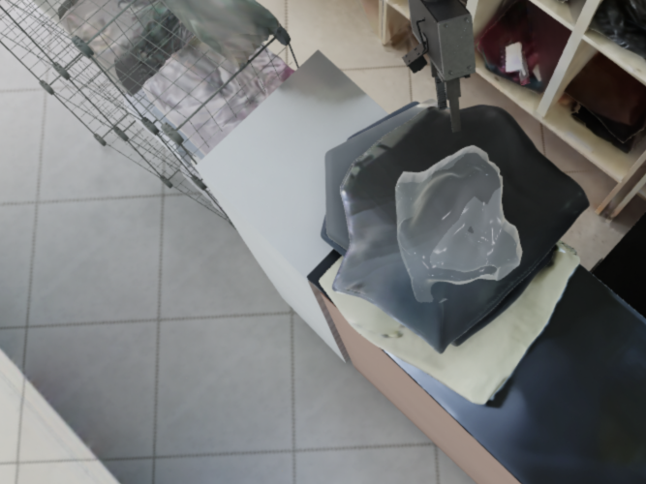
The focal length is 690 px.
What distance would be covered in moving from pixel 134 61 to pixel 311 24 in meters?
1.01

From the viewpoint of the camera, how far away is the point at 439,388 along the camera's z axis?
1054 millimetres

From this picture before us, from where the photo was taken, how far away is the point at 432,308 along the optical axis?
1.01 metres

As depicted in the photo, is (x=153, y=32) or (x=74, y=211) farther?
(x=74, y=211)

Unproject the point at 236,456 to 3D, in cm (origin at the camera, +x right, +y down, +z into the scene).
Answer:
(-26.0, 65.0, 206.4)

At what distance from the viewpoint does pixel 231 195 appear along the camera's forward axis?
121.8 cm

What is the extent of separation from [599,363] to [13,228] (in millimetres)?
1993

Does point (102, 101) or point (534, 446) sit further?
point (102, 101)

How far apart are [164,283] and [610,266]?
1365 mm

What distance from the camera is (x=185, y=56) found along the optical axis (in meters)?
1.55

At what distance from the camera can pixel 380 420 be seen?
205.4 centimetres

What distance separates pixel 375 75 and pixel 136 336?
1.19m

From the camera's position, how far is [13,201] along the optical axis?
7.888ft

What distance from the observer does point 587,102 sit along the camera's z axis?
6.423 feet

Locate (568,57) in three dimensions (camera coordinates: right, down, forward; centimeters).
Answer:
(62.7, -47.0, 175.7)

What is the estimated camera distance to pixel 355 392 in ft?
6.85

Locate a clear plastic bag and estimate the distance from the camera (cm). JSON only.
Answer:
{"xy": [430, 229], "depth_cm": 102.7}

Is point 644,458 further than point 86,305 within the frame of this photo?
No
